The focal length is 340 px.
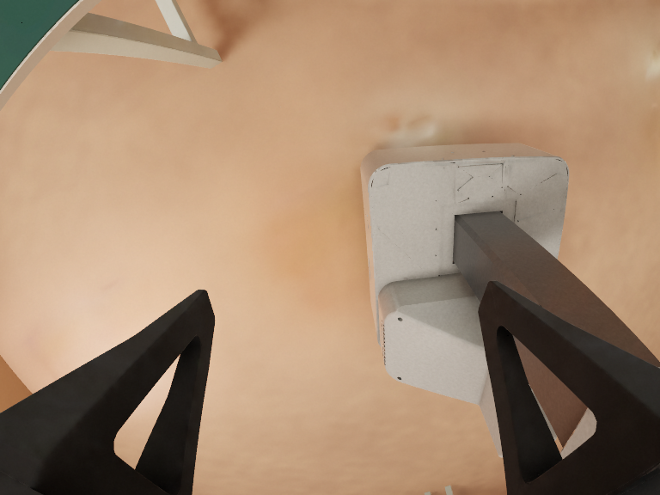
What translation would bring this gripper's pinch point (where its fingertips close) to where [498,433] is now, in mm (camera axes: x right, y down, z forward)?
(321, 345, 440)

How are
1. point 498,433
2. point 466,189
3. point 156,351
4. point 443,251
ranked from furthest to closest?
point 443,251 > point 466,189 > point 498,433 > point 156,351

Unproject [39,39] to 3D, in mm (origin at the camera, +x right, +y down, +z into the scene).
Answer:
(-209, -150, 150)

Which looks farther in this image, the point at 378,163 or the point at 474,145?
the point at 474,145

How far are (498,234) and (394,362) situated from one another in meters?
0.366

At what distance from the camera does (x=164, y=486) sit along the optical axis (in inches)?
2.79

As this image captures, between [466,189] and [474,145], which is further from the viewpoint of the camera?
[474,145]

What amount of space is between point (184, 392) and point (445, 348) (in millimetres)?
651

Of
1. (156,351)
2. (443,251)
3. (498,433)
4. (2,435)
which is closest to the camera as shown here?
(2,435)

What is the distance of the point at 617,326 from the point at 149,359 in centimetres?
49.1

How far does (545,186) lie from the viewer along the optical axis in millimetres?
686

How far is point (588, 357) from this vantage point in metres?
0.053

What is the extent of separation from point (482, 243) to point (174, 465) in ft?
2.013

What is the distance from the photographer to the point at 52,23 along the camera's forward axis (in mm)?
147

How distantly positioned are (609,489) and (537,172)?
793mm

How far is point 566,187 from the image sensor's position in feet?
2.248

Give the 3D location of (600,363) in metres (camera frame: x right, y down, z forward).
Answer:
(0.054, 0.023, 0.051)

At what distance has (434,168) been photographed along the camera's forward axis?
67.7 cm

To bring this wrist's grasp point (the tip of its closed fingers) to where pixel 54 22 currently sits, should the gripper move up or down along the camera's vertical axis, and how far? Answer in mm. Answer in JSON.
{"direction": "up", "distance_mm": 173}

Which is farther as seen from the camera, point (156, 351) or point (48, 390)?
point (156, 351)

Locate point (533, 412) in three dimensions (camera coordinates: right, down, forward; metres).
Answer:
(0.059, 0.048, 0.080)

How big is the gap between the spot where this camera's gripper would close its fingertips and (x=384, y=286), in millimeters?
700

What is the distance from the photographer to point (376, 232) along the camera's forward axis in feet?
2.423

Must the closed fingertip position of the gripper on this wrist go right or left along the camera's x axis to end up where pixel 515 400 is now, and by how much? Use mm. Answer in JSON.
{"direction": "right", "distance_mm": 47}

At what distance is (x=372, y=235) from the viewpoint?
0.741 metres

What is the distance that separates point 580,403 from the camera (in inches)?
11.16

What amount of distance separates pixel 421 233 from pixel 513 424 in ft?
2.234
